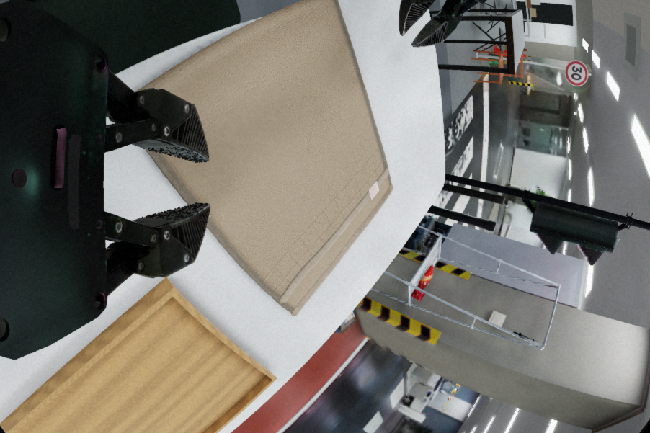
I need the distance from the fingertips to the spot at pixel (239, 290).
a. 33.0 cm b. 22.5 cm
b
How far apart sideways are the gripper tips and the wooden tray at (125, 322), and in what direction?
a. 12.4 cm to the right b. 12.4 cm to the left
b
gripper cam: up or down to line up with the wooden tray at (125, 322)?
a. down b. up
a
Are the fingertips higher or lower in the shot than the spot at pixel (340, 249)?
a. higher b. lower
a
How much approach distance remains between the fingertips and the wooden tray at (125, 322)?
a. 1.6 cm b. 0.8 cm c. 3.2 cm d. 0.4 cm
c
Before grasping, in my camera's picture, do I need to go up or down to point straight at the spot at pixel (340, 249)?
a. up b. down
b
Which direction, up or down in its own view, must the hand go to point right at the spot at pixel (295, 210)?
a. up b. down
b
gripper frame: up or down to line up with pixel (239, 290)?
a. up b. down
b
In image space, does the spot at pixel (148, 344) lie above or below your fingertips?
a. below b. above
a
